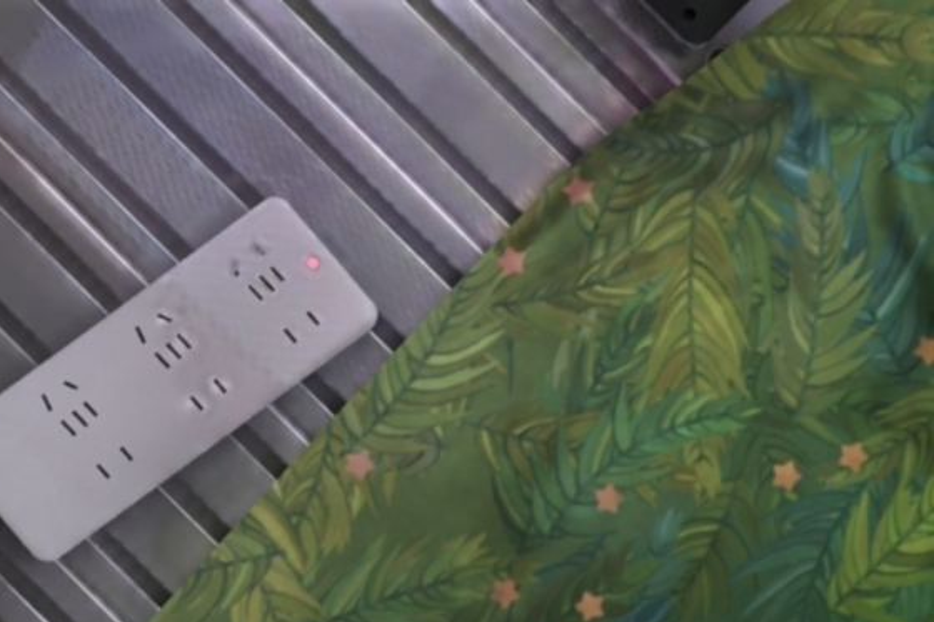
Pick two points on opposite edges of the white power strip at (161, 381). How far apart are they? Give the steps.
True size ~ 7.5 cm
Edge pixels: (112, 313), (210, 447)
Size in pixels = sqrt((210 - 112)**2 + (447 - 313)**2) = 166 px
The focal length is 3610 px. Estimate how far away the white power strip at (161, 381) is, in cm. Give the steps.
Depth = focal length * true size / size in pixels = 3610 * 7.5 / 166 = 163.1 cm
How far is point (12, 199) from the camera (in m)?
1.674
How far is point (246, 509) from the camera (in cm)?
165.6
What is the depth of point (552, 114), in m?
1.671
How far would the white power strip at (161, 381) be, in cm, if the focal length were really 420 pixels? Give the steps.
Depth = focal length * true size / size in pixels = 420 * 7.5 / 166 = 19.0 cm
